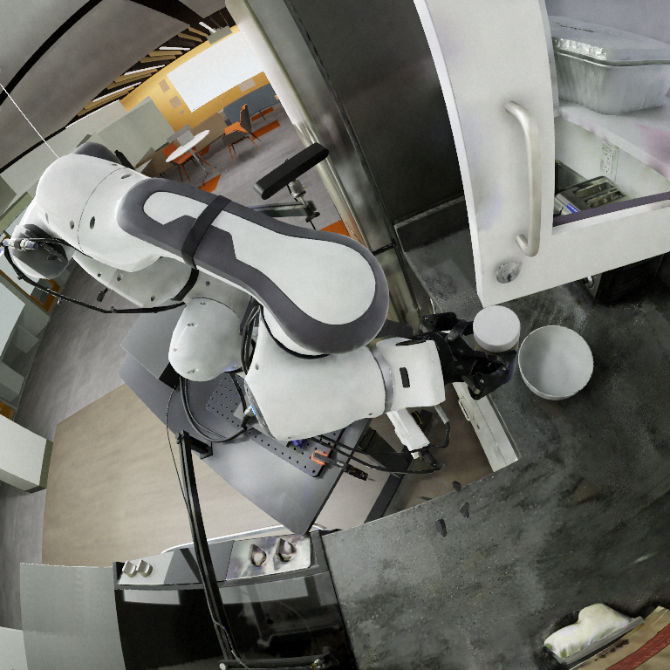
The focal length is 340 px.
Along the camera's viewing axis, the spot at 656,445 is 17.4 inches out.
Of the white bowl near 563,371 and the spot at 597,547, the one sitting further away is the white bowl near 563,371.
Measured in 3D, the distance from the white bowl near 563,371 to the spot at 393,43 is 33.6 inches.
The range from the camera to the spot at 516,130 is 5.9 inches.
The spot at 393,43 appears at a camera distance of 22.5 inches.
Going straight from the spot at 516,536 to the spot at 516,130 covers 25.7 inches.
